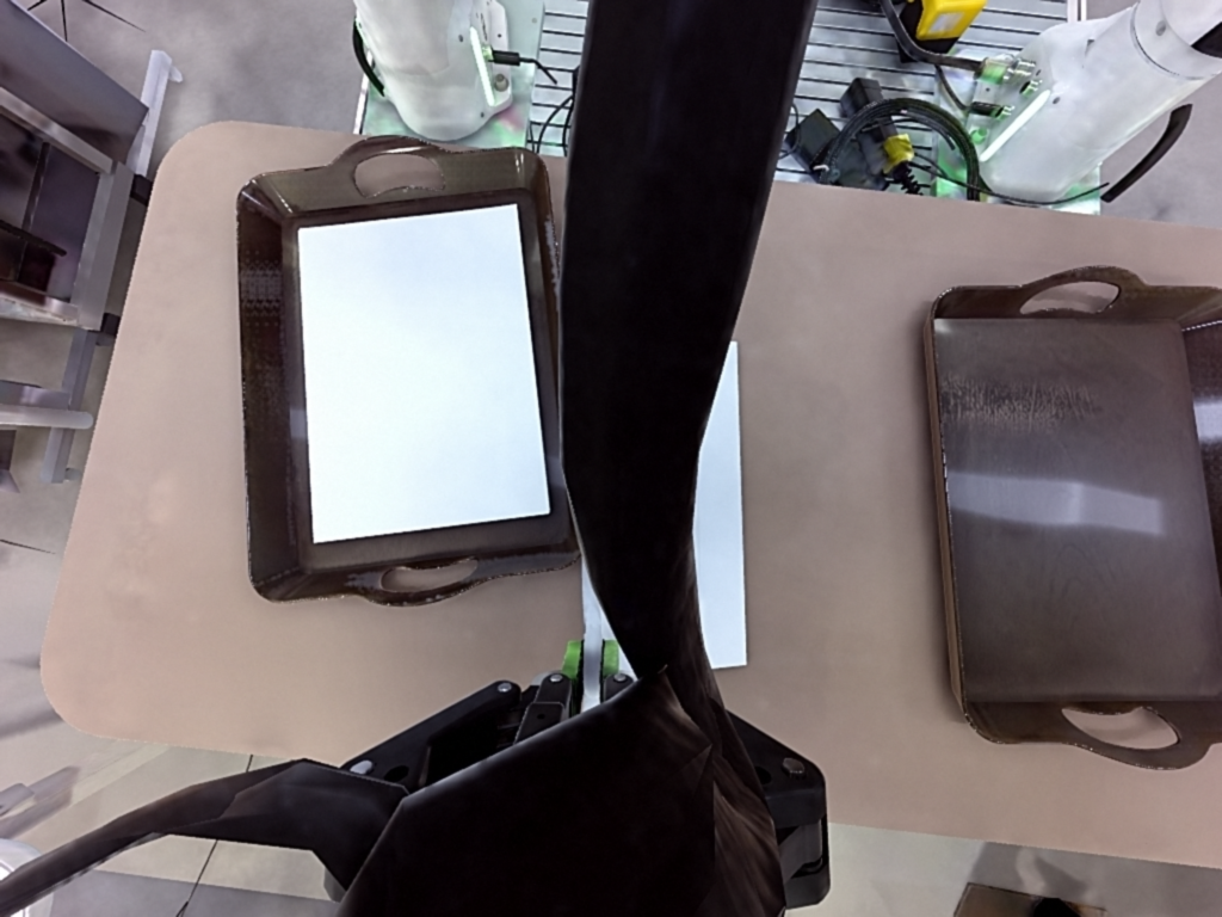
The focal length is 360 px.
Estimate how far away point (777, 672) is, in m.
0.33
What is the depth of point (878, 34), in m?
0.55
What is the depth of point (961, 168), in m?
0.52
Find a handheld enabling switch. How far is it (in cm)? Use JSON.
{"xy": [882, 167], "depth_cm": 48.7}
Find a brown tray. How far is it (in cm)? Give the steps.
Location: (269, 466)
Endpoints: (395, 135), (416, 606)
Size in pixels = sqrt((416 - 395)**2 + (606 - 135)**2) = 471 px
Physical size ~ 41.9 cm
Distance = focal length * physical size / size in pixels = 360 * 41.9 / 471 = 32.0 cm
